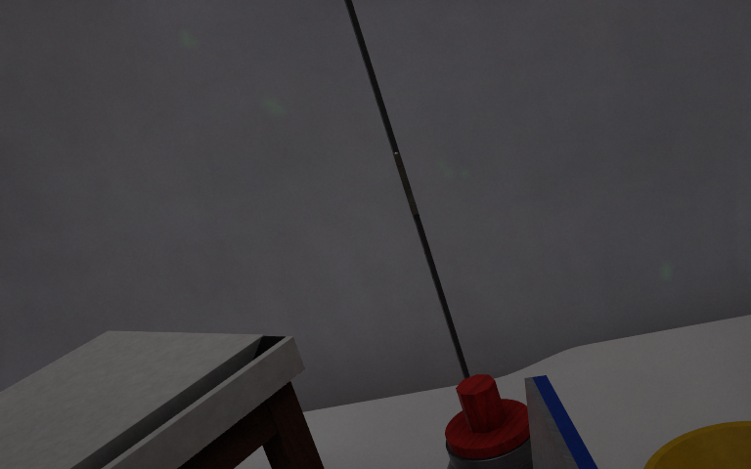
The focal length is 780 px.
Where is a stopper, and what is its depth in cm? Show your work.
Position in the image: (480, 404)
Endpoints: (487, 374), (487, 457)
Apparent span = 457 - 374 = 83 px
True span ≈ 3.5 cm
Distance from the camera = focal length × true span / apparent span = 780 × 3.5 / 83 = 32.9 cm
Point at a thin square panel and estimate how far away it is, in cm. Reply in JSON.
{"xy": [548, 448], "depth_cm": 22.3}
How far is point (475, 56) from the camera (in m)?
0.482
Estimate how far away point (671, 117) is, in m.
0.466
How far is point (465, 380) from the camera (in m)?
0.338
